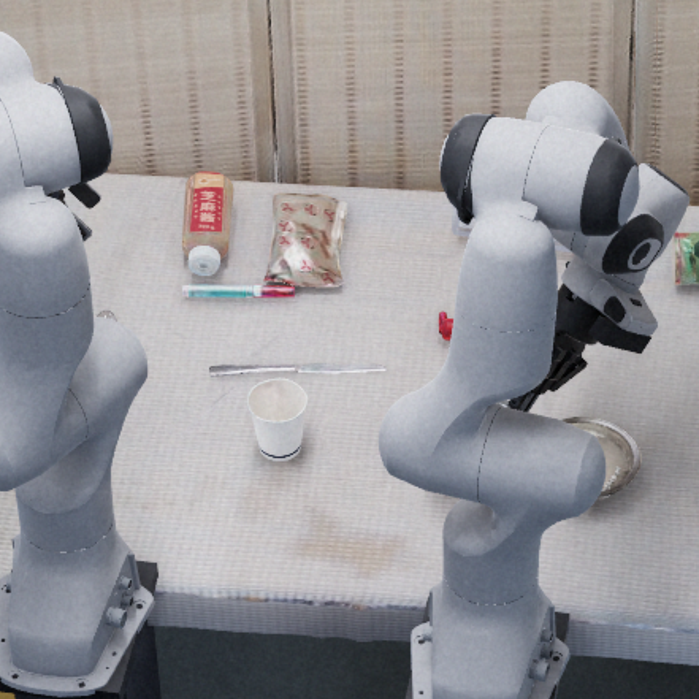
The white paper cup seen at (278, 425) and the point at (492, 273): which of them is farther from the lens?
The white paper cup seen at (278, 425)
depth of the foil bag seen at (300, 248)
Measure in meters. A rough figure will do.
4.7 meters
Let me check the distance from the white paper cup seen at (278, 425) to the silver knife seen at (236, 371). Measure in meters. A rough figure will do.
0.2 meters
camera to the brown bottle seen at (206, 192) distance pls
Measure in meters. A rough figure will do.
4.7 meters
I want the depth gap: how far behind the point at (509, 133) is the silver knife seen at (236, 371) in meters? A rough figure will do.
0.7 meters
